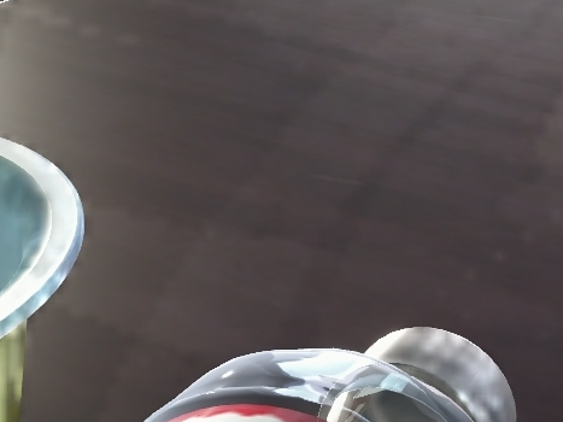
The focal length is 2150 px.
I need to know which is nearer the camera, the spot at pixel <476, 300> or the spot at pixel <82, 97>.
=> The spot at pixel <476, 300>.
How much farther away does the spot at pixel <42, 31> sit than the spot at pixel <200, 364>?
=> Approx. 225 mm.
Am I right that the spot at pixel <467, 151> is closer to the camera than the spot at pixel <88, 339>, or not?
=> No.
